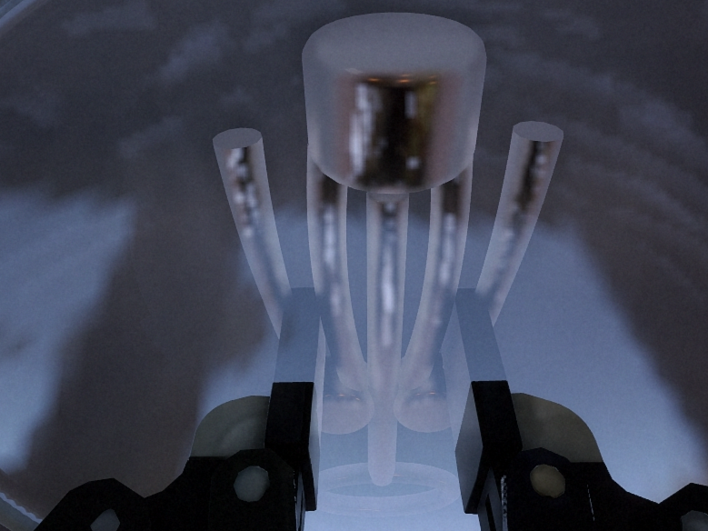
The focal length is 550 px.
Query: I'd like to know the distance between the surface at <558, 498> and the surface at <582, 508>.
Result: 3 millimetres
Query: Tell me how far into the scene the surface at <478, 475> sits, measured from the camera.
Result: 89 millimetres
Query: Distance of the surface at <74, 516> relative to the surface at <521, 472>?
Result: 61 millimetres
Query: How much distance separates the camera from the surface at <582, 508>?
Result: 74 millimetres
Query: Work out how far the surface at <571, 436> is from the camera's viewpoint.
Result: 89 millimetres
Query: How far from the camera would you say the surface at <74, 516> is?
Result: 73 millimetres
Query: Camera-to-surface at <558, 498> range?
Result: 75 millimetres
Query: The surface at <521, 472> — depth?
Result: 78 millimetres
